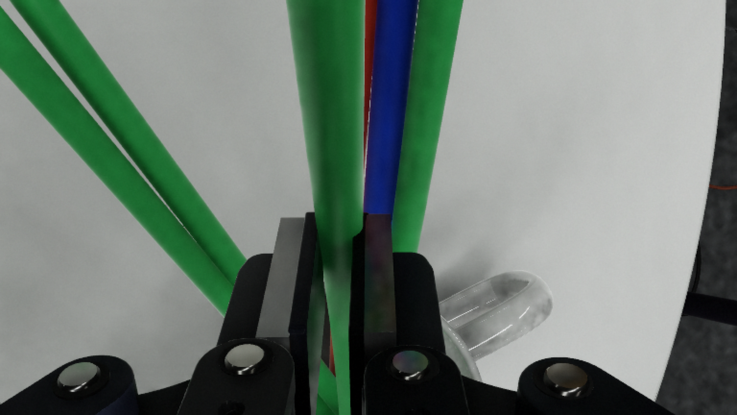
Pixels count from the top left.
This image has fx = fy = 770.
delta to the green straw at (424, 113) (gripper frame)	Right 1.7 centimeters, up 1.5 centimeters, forward 3.6 centimeters
